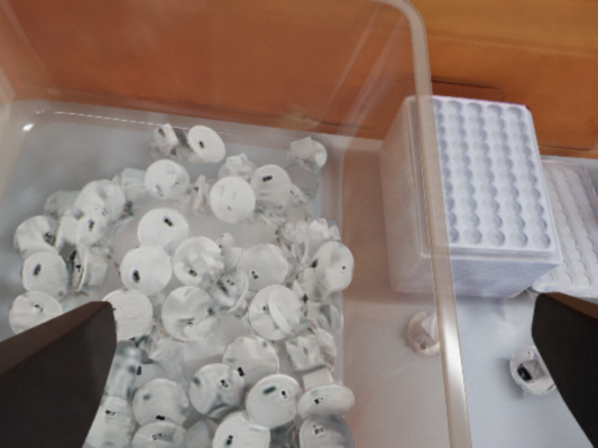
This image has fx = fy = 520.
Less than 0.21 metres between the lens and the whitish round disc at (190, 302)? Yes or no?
no
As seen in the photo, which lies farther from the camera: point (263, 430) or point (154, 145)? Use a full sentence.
Given point (263, 430) and point (154, 145), the farther one from the lens is point (154, 145).
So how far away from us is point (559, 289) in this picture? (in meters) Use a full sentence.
From where the picture was taken, point (559, 289) is about 0.392 metres away.
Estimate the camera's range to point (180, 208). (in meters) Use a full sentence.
The distance between the lens and point (180, 208) is 0.379 metres.
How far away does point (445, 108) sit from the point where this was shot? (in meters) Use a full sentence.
The image puts point (445, 108) at a depth of 0.379 metres.
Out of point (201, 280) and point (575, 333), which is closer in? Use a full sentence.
Of point (201, 280) and point (575, 333), the camera is closer to point (575, 333).
